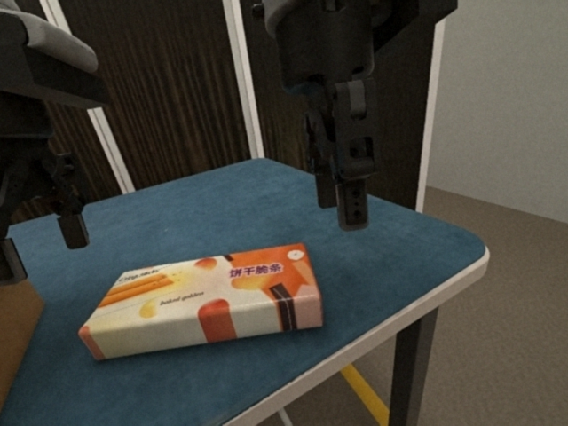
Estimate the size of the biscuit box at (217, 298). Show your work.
Actual span ≈ 22.3 cm
Endpoints: (88, 318), (316, 283)
Apparent span = √((316 - 88)² + (318 - 283)²) = 231 px
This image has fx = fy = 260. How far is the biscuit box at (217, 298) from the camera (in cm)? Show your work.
Depth = focal length × actual span / apparent span = 260 × 22.3 / 231 = 25.1 cm
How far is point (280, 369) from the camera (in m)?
0.219
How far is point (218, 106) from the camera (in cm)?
84.9
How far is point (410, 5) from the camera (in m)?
0.176
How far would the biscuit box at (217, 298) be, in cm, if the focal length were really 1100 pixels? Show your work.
Depth = focal length × actual span / apparent span = 1100 × 22.3 / 231 = 106.2 cm
